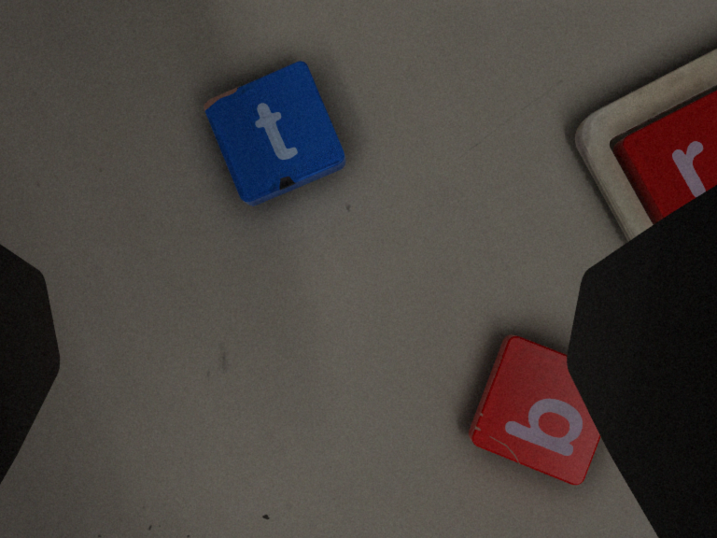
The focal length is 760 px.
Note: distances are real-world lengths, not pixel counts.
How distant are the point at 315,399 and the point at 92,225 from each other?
3.31 inches

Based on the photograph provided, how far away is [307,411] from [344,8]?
0.12 meters

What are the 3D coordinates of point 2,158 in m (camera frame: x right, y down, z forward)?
(-0.108, -0.034, 0.226)

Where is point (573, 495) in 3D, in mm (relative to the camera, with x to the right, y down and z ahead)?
(60, 63, 215)

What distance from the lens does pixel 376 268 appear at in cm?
22.0

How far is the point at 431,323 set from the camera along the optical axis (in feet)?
0.72

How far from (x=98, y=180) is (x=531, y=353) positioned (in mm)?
135

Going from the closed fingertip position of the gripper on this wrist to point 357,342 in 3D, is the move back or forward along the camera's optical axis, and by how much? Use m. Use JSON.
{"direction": "forward", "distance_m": 0.140}

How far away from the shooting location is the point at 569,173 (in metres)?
0.22

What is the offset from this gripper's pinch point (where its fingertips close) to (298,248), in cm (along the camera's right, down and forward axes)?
(-1.3, -1.1, 14.2)

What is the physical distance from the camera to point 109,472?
0.721 ft

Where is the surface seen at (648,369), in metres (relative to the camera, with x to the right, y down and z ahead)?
(0.024, 0.008, 0.063)

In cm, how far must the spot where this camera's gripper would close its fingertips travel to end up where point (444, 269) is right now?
14.4

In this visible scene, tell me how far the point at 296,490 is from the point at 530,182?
11.1 cm

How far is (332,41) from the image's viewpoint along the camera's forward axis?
0.22 m

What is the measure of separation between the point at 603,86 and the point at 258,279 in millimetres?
113

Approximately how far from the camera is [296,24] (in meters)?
0.23

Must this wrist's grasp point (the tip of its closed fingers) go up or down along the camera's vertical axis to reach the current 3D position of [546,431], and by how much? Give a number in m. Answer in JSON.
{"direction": "down", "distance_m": 0.039}

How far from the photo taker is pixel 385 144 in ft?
0.73

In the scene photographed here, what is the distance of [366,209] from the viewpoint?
221 millimetres

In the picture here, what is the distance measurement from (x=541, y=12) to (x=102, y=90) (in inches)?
5.18

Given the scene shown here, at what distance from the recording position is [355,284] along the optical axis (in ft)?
0.72
